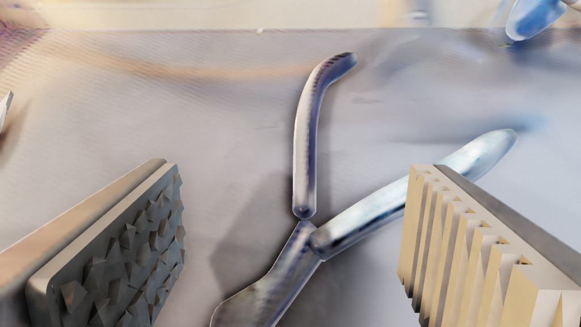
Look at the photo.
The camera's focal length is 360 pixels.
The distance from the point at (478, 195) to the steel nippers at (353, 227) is 35 mm.
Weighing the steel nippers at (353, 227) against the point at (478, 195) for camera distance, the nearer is the point at (478, 195).
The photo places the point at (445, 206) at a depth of 54 mm.
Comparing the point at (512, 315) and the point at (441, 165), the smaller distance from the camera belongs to the point at (512, 315).
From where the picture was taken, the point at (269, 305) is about 76 mm away.
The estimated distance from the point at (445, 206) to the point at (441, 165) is 16 mm.
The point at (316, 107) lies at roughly 112 mm from the camera.
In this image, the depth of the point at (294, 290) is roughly 78 mm.
